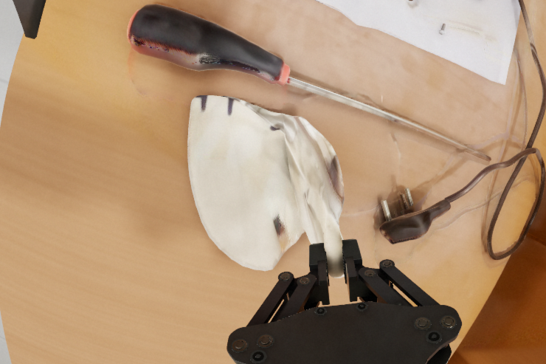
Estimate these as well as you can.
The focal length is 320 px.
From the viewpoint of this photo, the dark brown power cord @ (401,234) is 256 mm away.
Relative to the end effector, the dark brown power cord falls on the right.
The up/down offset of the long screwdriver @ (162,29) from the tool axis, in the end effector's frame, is 119 mm up.
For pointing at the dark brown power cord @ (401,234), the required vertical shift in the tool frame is down.
